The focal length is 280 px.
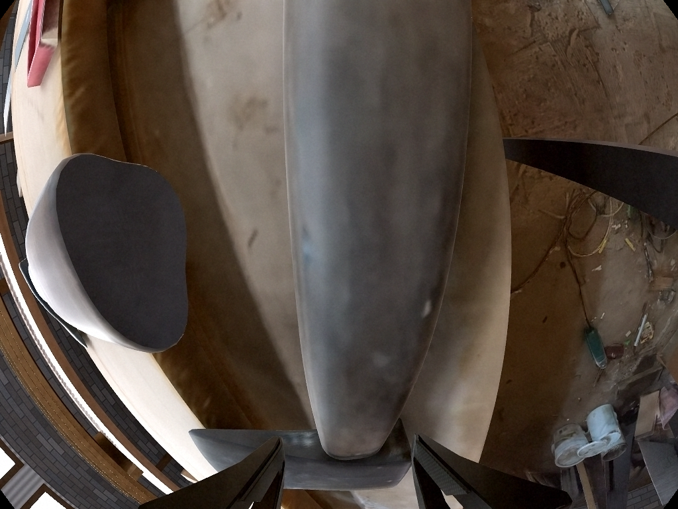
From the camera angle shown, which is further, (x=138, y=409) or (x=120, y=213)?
(x=138, y=409)

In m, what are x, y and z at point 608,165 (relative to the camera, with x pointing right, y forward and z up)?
(0.218, 0.148, 0.072)

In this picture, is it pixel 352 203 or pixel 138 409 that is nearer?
pixel 352 203

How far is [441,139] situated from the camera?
0.06m

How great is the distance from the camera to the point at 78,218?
1.73 inches

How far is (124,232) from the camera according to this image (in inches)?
2.20

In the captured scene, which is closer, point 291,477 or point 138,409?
point 291,477

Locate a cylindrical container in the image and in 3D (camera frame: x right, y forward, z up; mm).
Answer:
(604,425), at (1434, 847, -922)

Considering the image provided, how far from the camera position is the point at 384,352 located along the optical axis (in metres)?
0.09

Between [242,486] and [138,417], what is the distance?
0.908 feet

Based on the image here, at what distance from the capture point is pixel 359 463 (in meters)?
0.12

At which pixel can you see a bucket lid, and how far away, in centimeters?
(596, 448), 82.2 centimeters

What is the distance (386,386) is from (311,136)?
89 millimetres

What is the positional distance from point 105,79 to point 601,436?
6.515 feet

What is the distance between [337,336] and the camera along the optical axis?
8.5 centimetres

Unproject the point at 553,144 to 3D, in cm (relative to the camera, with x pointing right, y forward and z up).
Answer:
(25.3, 25.0, 13.0)

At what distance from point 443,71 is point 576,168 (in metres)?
0.27

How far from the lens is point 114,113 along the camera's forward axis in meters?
0.10

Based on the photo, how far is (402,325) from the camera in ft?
0.28
